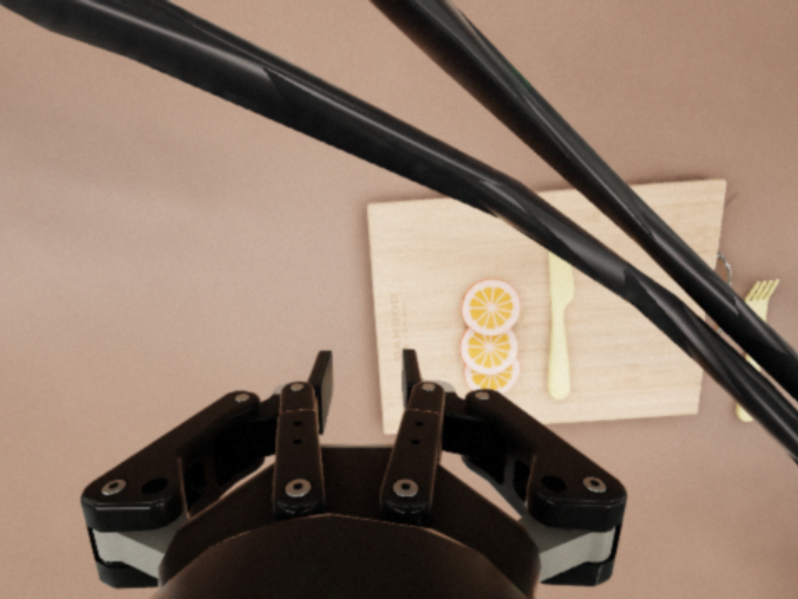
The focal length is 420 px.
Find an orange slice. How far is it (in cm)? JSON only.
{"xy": [474, 383], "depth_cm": 42.5}
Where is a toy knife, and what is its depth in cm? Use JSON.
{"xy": [565, 282], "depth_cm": 40.0}
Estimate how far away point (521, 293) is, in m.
0.407
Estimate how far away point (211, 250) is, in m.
0.413
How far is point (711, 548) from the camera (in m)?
0.506
